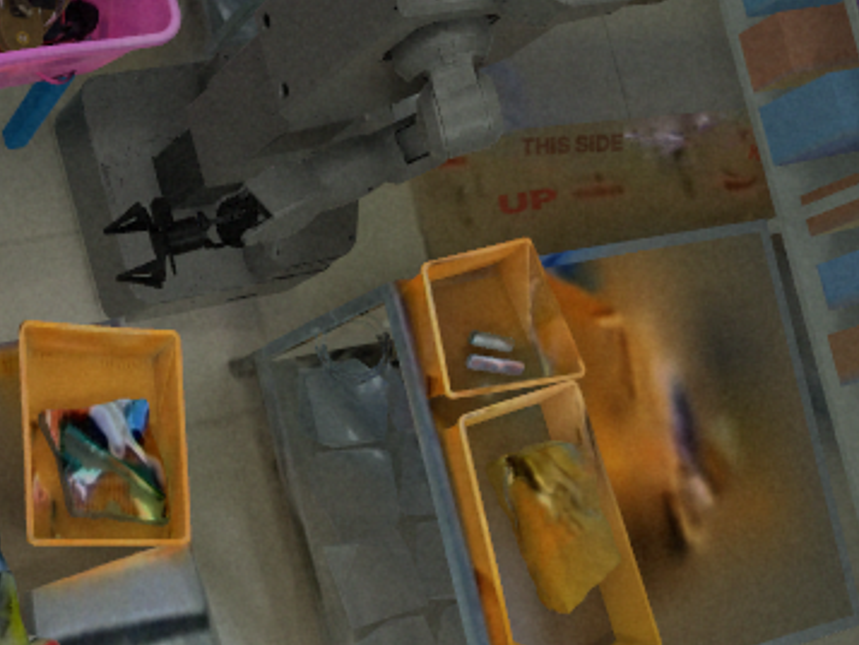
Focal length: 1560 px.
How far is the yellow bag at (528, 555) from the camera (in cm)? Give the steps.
Actual span ≈ 30.8 cm
Edges: (474, 573), (625, 525)
Apparent span = √((625 - 474)² + (573 - 525)²) = 158 px
Distance = focal length × actual span / apparent span = 1560 × 30.8 / 158 = 304.1 cm
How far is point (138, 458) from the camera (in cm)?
262.0
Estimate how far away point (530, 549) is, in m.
2.908
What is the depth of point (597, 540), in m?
2.933
